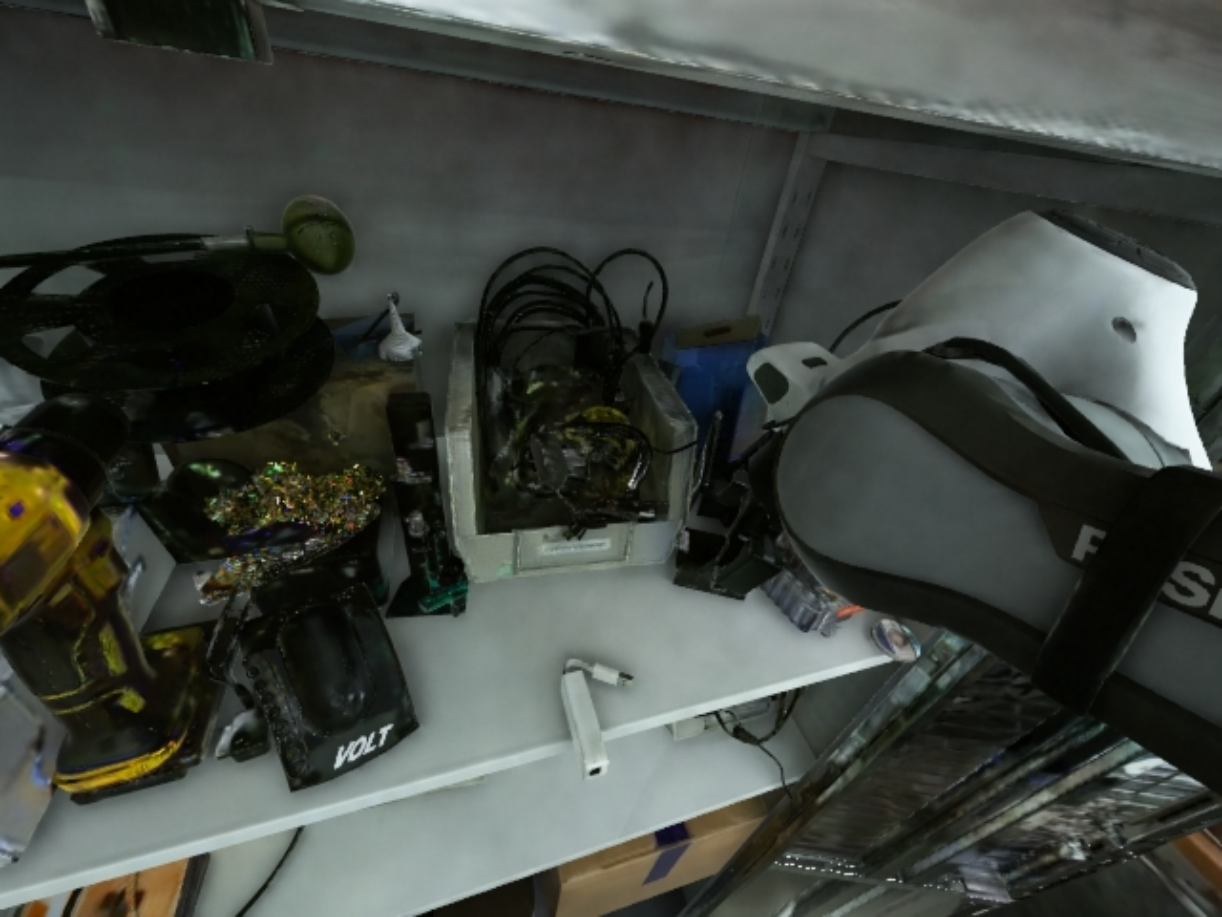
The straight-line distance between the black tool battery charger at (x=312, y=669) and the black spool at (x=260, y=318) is 273 millimetres.
